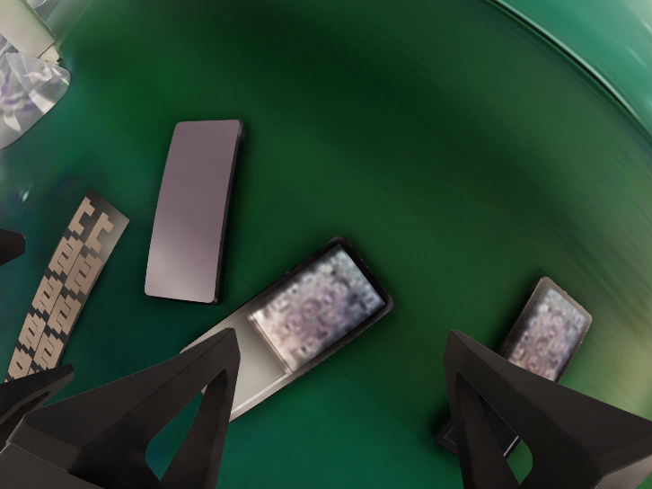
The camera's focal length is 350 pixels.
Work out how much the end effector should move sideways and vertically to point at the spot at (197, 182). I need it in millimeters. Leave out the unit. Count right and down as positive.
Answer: (-95, -27)
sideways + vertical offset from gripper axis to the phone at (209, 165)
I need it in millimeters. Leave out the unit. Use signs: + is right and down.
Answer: (-88, -36)
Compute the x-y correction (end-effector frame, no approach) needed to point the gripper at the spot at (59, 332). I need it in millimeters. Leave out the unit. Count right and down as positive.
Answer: (-213, +65)
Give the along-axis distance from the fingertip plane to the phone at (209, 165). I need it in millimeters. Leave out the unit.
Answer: 123
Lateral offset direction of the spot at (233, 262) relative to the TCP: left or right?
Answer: left
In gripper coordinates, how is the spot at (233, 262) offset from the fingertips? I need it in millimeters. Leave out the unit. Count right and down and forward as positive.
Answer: (-69, +20, +97)
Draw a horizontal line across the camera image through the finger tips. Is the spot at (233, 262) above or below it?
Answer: above
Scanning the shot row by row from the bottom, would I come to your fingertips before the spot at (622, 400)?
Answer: no
